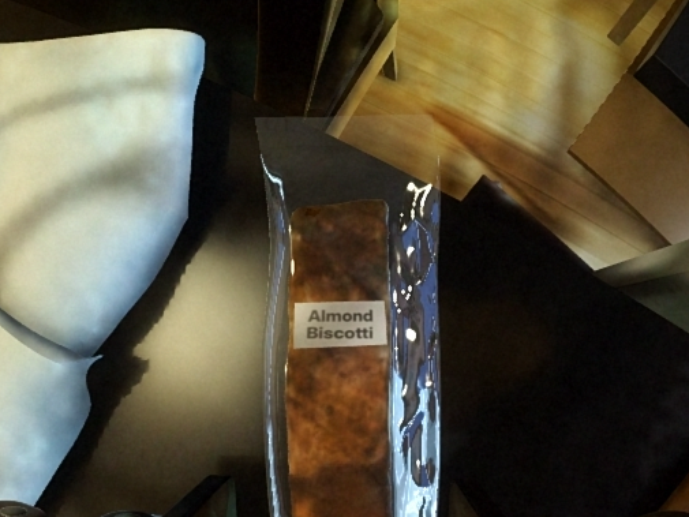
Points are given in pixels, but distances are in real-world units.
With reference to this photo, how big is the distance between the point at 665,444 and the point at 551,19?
3.558 feet

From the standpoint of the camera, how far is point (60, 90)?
0.425 ft

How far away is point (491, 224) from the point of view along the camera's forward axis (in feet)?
0.458

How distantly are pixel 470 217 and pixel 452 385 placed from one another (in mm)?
46

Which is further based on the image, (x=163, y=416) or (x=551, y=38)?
(x=551, y=38)

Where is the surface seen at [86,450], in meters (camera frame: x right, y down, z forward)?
(-0.077, 0.056, 0.132)

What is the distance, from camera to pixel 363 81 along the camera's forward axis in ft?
1.709

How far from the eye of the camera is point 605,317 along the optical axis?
0.134m

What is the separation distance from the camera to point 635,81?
843 millimetres

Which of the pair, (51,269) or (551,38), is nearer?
(51,269)

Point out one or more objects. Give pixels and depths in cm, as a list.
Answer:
- brown snack bar [379, 345]: 11.3 cm

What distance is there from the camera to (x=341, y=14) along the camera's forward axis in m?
0.488

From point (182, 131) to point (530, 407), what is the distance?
0.118 meters

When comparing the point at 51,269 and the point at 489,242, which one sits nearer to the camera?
the point at 51,269

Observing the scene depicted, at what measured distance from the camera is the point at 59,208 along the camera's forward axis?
0.382 ft

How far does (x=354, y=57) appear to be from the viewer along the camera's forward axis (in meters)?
0.479

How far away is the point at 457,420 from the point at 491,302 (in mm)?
34

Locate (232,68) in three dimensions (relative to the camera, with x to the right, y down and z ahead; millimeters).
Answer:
(-112, -188, 481)
